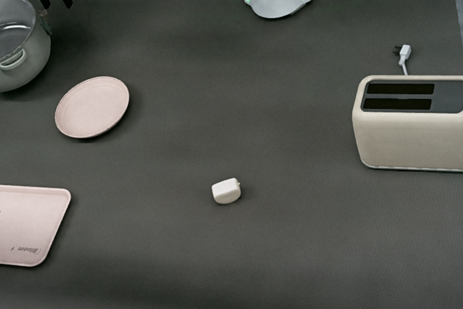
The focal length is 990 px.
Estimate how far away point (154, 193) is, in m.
2.30
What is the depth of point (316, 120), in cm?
228.9
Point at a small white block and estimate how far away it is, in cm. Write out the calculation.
Position in the image: (228, 189)
Edge pixels: (213, 196), (239, 187)
Size in pixels = sqrt((239 - 213)^2 + (196 - 187)^2) = 28 px
Physical size: about 6.2 cm
Depth = focal length * physical size / size in pixels = 990 * 6.2 / 28 = 219.2 cm
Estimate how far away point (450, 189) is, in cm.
206.3
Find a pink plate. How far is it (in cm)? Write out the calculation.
Position in the image: (102, 111)
Edge pixels: (57, 125), (128, 89)
Size in pixels = sqrt((128 - 57)^2 + (125 - 89)^2) = 80 px
Physical size: about 20.1 cm
Depth = focal length * physical size / size in pixels = 990 * 20.1 / 80 = 248.7 cm
